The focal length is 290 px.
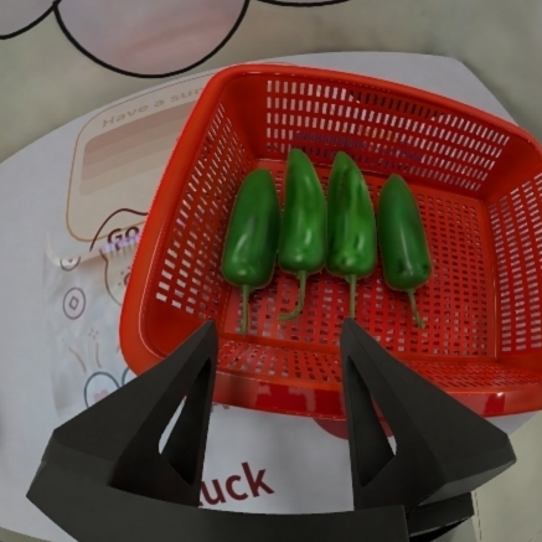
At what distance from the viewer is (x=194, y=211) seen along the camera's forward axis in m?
0.19

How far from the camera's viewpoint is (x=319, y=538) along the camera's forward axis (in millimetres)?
30

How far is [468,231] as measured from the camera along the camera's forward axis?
0.850ft

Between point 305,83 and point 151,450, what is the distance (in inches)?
10.38

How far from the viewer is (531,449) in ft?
2.42

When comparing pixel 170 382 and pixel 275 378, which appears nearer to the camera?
pixel 170 382

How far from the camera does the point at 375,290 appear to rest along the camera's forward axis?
24.3cm

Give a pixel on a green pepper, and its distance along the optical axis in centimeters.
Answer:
[401, 226], 21.8 centimeters

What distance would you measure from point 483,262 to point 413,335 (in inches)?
4.69

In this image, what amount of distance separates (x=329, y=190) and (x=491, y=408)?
8.35 inches

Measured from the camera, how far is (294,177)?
24.4 centimetres

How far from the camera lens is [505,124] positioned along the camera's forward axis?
194mm

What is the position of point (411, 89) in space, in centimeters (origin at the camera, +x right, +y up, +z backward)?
(12.4, 16.3, -20.3)

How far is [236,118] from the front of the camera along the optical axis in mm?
238

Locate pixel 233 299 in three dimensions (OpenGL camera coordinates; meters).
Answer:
(-0.032, -0.024, -0.244)

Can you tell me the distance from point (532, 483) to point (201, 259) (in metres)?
1.66

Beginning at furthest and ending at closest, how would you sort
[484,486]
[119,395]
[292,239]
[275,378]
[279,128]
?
[484,486], [279,128], [292,239], [275,378], [119,395]
